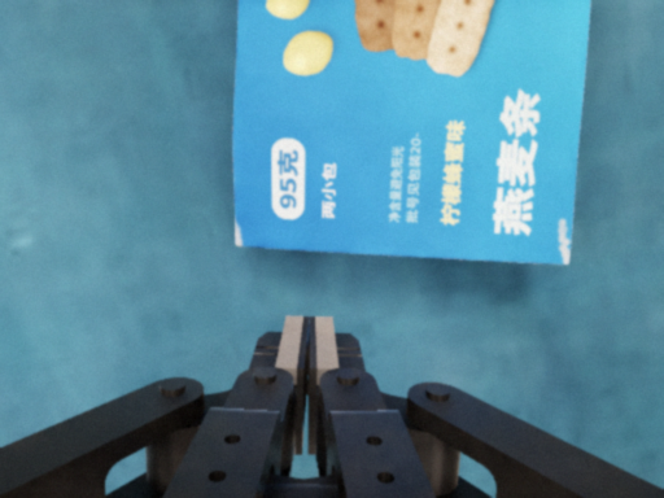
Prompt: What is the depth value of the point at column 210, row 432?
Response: 8.6 centimetres

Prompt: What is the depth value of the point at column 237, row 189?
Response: 15.6 centimetres

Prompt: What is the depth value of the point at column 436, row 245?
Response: 15.8 centimetres

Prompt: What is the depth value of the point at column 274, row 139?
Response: 15.4 centimetres

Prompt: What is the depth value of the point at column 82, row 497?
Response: 8.8 centimetres

